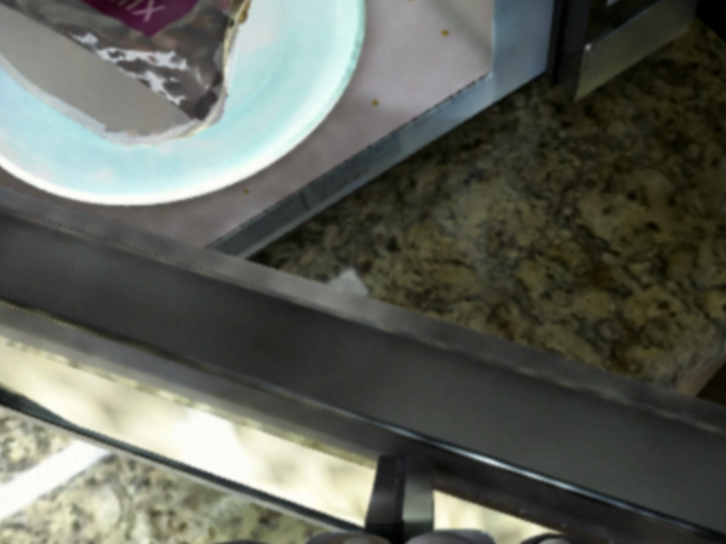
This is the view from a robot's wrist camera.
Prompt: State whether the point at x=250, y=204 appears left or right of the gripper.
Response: left

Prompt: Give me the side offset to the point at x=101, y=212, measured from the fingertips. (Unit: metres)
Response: 0.195 metres to the left

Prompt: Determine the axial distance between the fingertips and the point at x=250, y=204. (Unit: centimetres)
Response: 30.3 centimetres

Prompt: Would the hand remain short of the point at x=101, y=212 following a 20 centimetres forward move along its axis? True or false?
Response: true

